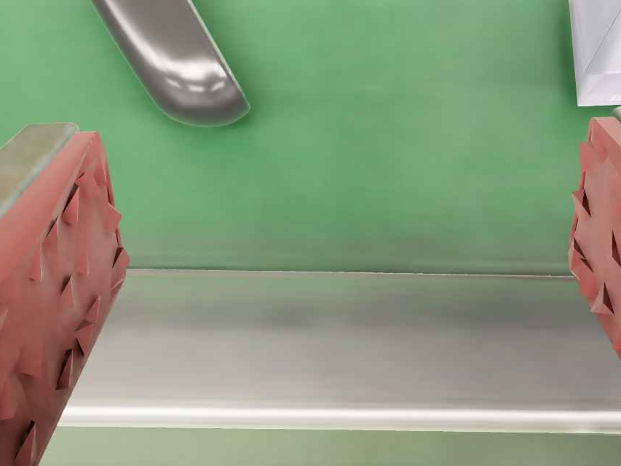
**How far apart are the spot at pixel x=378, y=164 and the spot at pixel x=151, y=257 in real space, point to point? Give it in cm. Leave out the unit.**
7.1

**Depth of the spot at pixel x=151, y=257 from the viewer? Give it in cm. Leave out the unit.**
20.5

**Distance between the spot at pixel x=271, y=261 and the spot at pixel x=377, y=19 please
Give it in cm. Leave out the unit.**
8.1

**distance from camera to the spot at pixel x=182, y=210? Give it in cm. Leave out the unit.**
20.8

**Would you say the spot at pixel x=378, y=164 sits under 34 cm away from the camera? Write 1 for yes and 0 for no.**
1

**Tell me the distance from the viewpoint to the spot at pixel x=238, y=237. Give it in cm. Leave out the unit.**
20.7

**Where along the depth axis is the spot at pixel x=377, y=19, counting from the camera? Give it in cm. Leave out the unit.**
22.1

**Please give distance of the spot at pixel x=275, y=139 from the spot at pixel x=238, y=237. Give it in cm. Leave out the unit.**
3.1

